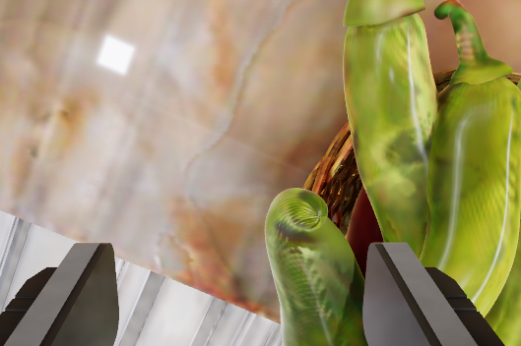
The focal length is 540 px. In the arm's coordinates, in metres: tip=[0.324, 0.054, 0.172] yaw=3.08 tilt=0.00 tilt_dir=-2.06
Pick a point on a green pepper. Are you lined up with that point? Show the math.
Green pepper: pixel (488, 130)
Going straight down, the gripper lands at: (240, 110)
Offset right in the picture ≈ 0.090 m
Offset up in the picture ≈ 0.011 m (measured parallel to the ground, though from here the point appears below the landing spot)
Picture right, in the arm's axes = (cos(yaw), sin(yaw)) = (cos(3.08), sin(3.08)) = (-0.998, 0.062)
Picture up, in the arm's axes = (-sin(yaw), cos(yaw)) = (-0.062, -0.998)
Move = offset right · picture right + offset up · picture up = 0.090 · (-0.998, 0.062) + 0.011 · (-0.062, -0.998) = (-0.091, -0.005) m
Goal = tip + move = (0.324, 0.054) + (-0.091, -0.005) = (0.233, 0.049) m
Distance to move = √((-0.091)² + (-0.005)²) = 0.091 m
Lined up (within 0.02 m)? 0.091 ≥ 0.02, so no
